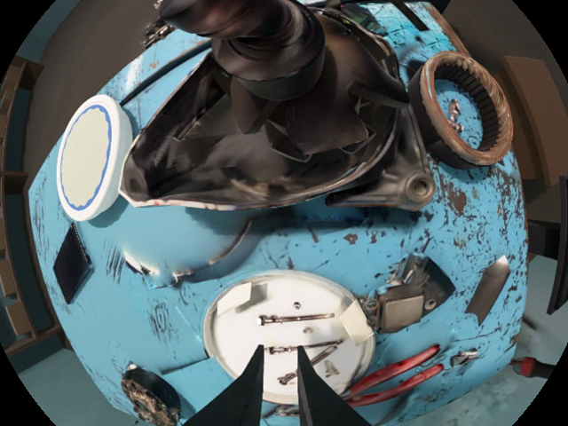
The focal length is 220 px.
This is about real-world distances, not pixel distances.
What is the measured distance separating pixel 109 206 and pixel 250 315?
0.695 ft

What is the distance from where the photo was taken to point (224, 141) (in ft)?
0.467

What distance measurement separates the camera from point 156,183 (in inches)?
5.27

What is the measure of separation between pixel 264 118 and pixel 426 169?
0.088 meters

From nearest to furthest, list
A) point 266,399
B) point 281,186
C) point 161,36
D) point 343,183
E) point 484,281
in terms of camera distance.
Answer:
1. point 343,183
2. point 281,186
3. point 484,281
4. point 266,399
5. point 161,36

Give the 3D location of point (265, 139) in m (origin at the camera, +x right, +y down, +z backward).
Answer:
(-0.012, -0.049, -0.138)

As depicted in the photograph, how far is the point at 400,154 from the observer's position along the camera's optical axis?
10.4 cm

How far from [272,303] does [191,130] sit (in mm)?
154

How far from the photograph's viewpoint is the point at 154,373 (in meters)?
0.218

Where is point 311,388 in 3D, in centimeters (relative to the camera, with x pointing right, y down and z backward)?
(1.0, 6.8, -6.3)

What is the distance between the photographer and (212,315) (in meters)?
0.190

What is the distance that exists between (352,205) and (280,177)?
0.046 meters

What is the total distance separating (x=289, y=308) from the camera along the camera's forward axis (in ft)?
0.583

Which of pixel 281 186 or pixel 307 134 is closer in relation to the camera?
pixel 307 134

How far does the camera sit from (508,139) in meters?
0.104

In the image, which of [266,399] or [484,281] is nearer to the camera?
[484,281]

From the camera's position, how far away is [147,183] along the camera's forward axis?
131 millimetres
